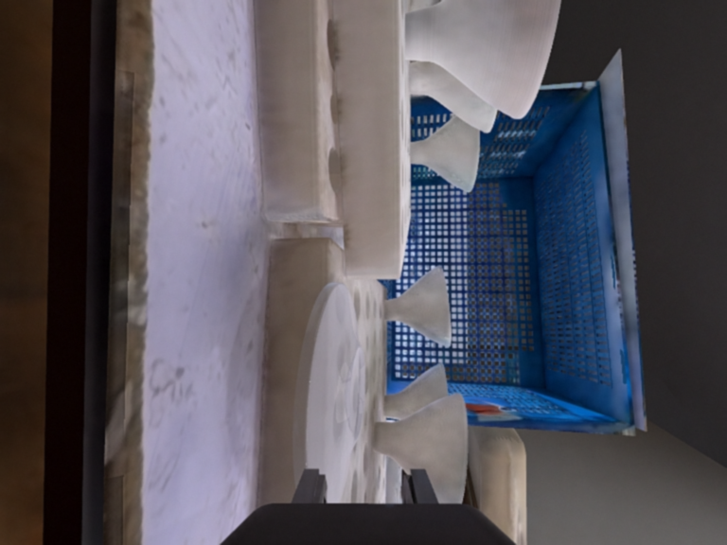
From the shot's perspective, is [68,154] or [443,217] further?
[443,217]

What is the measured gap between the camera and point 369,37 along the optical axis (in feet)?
0.609

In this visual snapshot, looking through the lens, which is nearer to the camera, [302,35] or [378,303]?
[302,35]

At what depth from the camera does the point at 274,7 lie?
0.555ft

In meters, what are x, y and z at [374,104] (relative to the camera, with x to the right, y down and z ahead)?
(0.006, -0.095, 0.194)

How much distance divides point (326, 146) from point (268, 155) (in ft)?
0.102

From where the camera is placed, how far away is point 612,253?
0.570 m

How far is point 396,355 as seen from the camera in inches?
36.77

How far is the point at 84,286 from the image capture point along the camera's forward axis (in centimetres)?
11.5

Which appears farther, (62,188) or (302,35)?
(302,35)

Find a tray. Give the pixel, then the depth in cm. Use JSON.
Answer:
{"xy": [377, 42], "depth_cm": 18.6}

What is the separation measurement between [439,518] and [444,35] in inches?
11.17

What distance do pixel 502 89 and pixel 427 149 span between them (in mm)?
259

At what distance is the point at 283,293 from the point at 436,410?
0.250 m

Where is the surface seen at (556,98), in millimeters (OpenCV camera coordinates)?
(367, -331, 655)

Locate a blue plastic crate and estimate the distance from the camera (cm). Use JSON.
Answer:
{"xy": [595, 308], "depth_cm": 62.8}

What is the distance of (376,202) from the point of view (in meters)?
0.208

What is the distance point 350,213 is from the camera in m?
0.213

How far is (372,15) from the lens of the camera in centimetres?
18.3
